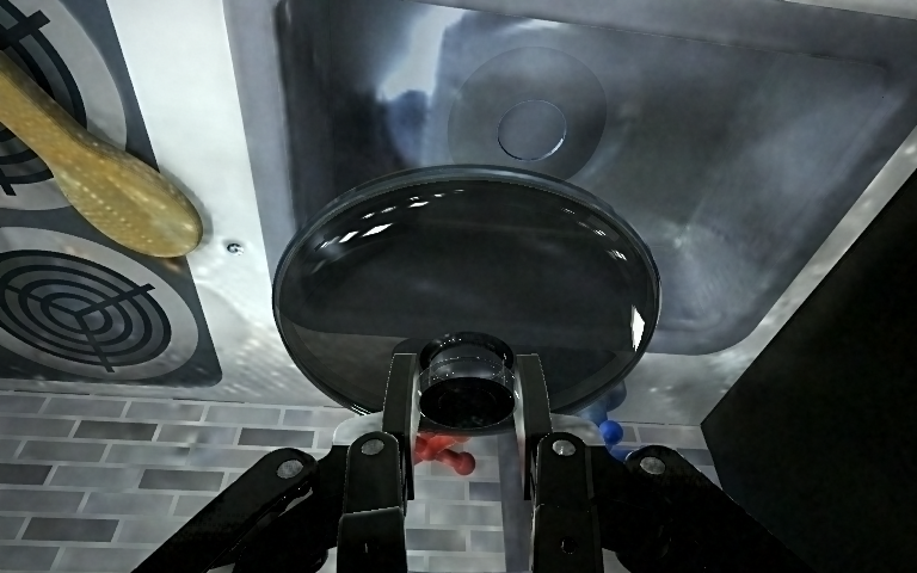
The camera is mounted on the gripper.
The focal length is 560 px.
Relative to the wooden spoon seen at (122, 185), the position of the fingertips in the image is lower.
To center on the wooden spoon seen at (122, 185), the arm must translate left.
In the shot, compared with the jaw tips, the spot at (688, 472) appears lower.
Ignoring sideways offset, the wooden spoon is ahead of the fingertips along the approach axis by 7.3 cm.
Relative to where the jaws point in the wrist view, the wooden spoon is 4.1 cm up.
